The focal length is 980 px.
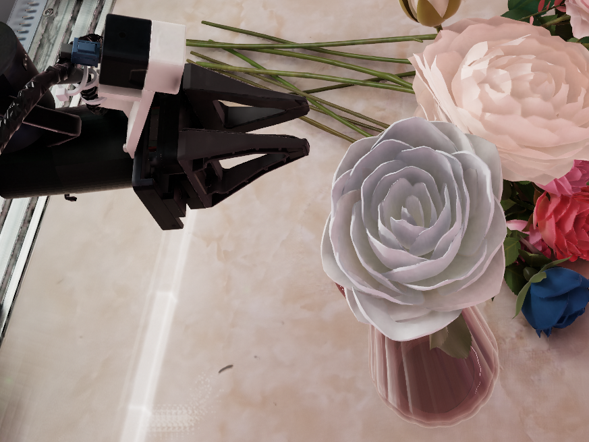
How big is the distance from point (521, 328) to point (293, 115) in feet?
1.029

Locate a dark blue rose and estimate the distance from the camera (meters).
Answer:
(542, 304), 0.783 meters

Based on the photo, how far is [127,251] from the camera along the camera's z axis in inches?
37.95

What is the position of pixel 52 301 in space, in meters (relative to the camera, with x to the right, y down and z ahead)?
(-0.235, 0.078, 0.954)

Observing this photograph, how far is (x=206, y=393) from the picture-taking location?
863 mm

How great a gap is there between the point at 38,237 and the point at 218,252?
199 millimetres

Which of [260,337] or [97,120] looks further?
[260,337]

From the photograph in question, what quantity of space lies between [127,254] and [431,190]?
627 millimetres

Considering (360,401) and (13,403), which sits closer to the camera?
(360,401)

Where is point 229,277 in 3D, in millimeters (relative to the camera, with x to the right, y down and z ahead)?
(-61, 53, 920)

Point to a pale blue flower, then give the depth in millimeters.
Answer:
(396, 202), 380 millimeters

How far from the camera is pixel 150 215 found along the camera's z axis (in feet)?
3.216

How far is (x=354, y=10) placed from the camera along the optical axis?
106.2 cm

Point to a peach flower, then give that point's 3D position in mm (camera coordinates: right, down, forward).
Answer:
[516,76], at (86, -56, 378)

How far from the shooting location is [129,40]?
536 millimetres

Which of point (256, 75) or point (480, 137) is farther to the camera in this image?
point (256, 75)

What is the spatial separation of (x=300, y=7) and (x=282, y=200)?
0.253m

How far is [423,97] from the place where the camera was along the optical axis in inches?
17.26

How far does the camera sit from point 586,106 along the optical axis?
1.306ft

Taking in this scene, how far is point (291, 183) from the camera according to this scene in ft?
3.150
